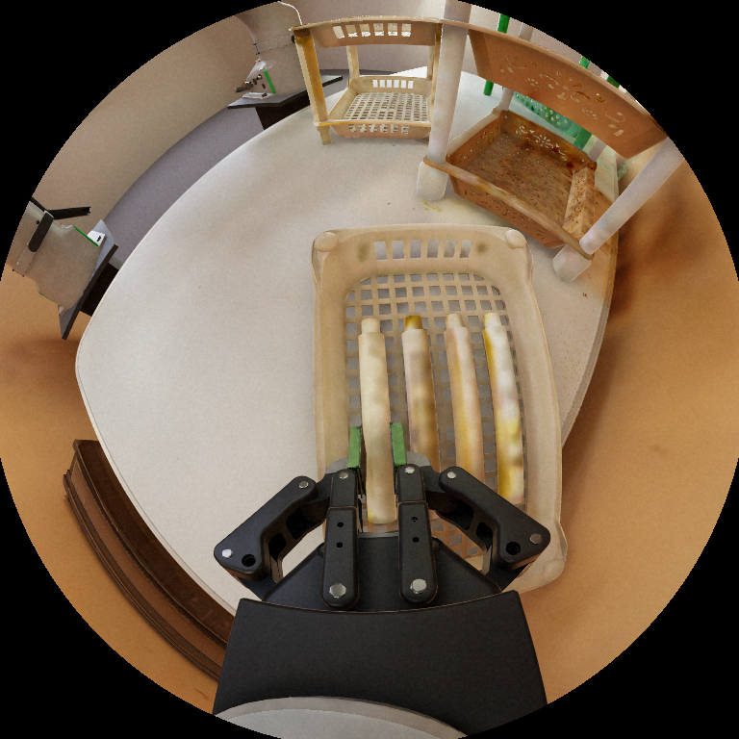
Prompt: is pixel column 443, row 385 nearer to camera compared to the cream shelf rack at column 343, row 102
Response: Yes.

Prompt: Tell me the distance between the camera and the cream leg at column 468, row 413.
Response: The cream leg at column 468, row 413 has a depth from the camera of 165 mm.

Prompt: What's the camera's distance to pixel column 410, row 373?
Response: Pixel column 410, row 373 lies at roughly 176 mm from the camera.

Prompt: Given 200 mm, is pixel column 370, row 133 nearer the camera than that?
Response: No.

